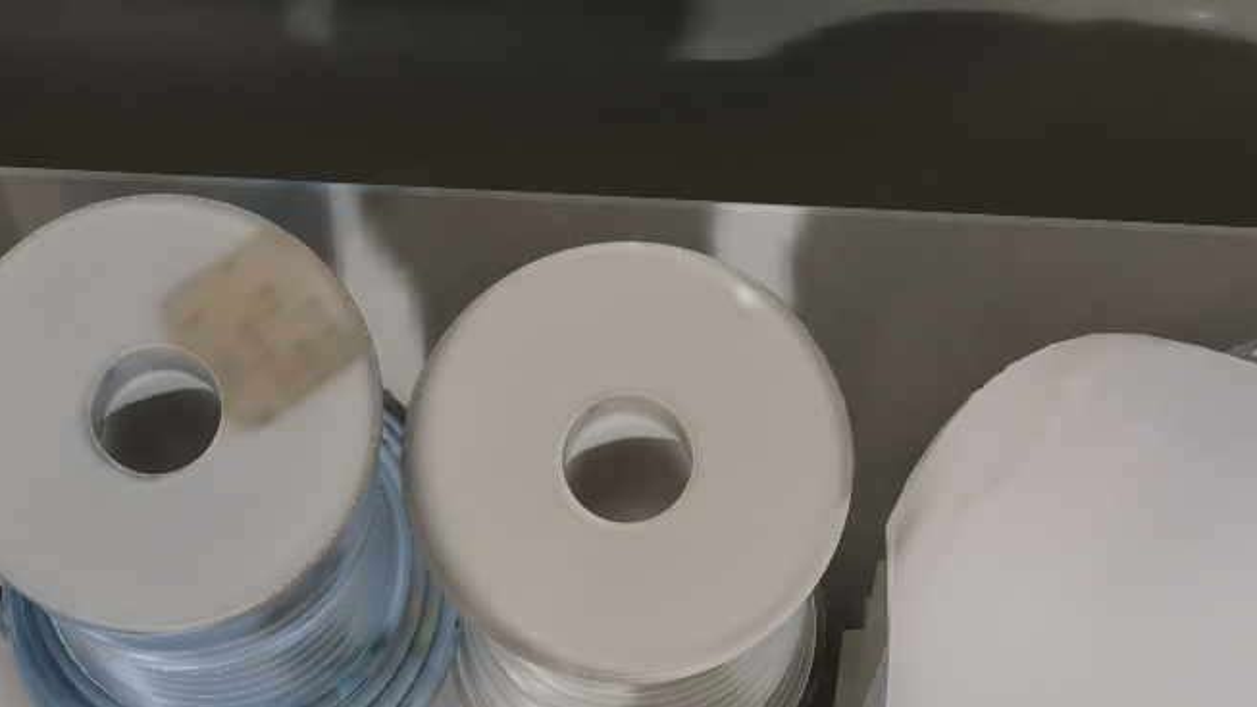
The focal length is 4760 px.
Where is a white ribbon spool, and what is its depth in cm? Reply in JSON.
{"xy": [659, 667], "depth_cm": 55.9}
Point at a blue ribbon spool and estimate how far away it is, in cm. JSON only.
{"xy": [131, 515], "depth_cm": 56.2}
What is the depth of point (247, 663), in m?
0.60
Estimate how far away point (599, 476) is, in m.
0.60
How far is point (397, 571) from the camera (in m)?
0.65
